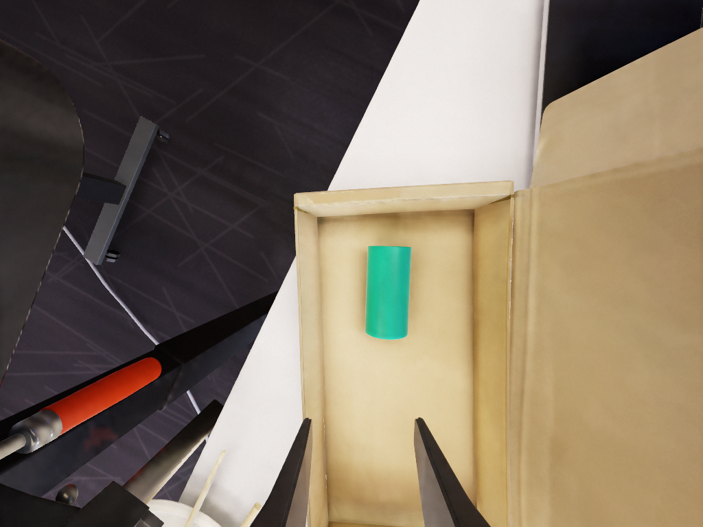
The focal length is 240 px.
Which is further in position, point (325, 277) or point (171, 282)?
point (171, 282)

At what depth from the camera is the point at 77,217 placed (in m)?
1.031

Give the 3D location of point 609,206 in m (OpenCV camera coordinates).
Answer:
(0.103, -0.023, 0.096)

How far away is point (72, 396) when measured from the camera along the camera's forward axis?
166 mm

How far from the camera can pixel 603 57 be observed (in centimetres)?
14.8

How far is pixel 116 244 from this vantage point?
3.355 feet

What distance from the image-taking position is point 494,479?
0.152m

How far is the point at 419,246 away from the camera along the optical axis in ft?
0.575

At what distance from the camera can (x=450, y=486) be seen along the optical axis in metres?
0.068

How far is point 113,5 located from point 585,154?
5.505 ft

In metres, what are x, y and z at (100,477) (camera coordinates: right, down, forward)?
(-1.154, 0.987, 1.102)

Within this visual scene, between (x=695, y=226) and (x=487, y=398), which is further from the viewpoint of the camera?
(x=487, y=398)

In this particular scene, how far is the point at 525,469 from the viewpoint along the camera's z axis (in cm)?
13.0

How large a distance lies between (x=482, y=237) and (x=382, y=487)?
20.6 centimetres

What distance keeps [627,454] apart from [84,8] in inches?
72.67

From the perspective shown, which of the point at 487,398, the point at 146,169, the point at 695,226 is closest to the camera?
the point at 695,226

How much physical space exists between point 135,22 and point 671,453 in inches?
65.43
